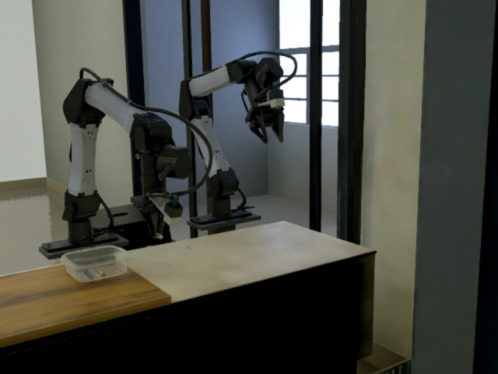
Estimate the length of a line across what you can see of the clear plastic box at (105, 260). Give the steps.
Real size ~ 14.9 cm
Opposite edges: (66, 269), (130, 256)
Size in the image = sqrt((130 - 66)**2 + (269 - 256)**2) = 65 px
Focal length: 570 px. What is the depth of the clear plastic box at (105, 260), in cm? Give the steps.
Depth = focal length * real size / size in the image = 570 * 14.9 / 65 = 130.7 cm
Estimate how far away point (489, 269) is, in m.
1.485
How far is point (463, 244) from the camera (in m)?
1.488
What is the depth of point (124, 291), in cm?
122.3
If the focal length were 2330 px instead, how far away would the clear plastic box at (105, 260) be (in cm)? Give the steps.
Depth = focal length * real size / size in the image = 2330 * 14.9 / 65 = 534.1 cm
